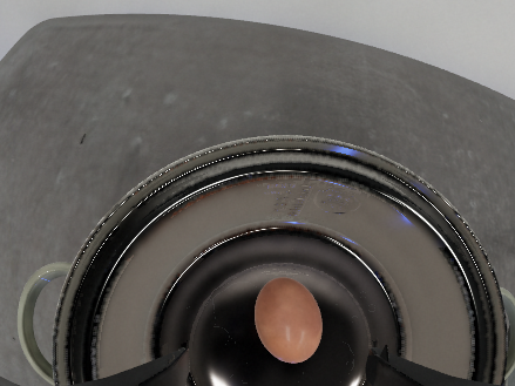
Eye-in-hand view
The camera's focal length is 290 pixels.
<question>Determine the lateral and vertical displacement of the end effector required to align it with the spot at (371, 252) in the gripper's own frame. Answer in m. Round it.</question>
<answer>In the tool frame, pointing the fingers straight at the spot at (371, 252) calls for a shift of 0.07 m to the right and 0.02 m up.</answer>
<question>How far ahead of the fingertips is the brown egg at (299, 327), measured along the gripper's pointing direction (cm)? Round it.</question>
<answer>That'd be 6 cm.</answer>
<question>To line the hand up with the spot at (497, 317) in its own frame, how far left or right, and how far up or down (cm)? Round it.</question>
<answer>The sideways and vertical offset from the gripper's axis to the spot at (497, 317) is 13 cm to the right and 1 cm down.</answer>
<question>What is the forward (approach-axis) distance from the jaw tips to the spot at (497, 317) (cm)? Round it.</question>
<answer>Estimated 3 cm.</answer>
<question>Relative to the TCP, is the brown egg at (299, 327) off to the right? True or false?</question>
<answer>true</answer>
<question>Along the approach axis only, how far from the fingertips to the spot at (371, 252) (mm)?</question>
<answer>Roughly 117 mm.</answer>
